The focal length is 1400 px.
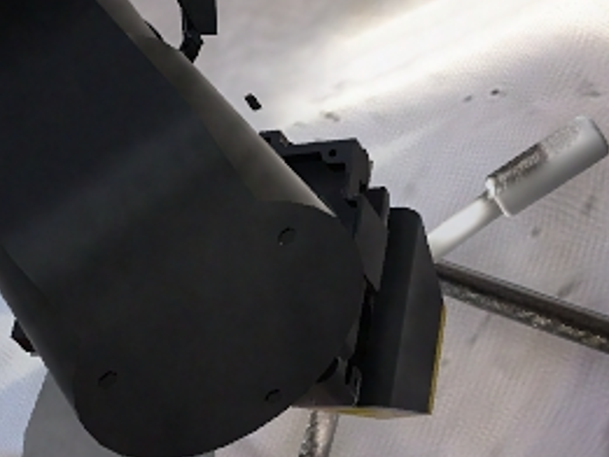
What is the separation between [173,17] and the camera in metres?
0.61

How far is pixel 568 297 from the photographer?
46.7cm

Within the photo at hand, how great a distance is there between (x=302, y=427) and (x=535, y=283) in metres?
0.09

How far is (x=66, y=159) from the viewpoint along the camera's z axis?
214mm

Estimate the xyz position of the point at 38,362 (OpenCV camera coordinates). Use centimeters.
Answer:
(-10.1, 5.1, 52.7)

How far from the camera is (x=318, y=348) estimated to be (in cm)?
25.5

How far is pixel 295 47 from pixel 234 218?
360 mm

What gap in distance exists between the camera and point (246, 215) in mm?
224

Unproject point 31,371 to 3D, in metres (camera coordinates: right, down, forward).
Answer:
(-0.104, 0.055, 0.526)

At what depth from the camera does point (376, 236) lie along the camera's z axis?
351 mm

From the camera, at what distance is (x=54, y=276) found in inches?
8.28

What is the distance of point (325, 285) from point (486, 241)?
0.829 feet

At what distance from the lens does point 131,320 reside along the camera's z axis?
0.22 meters

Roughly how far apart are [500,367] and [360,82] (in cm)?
14.4

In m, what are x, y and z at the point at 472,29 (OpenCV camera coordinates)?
(0.065, -0.077, 0.549)

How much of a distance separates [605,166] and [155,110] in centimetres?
29.9

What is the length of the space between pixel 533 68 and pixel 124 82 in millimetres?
324

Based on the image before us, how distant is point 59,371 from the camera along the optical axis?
9.09 inches
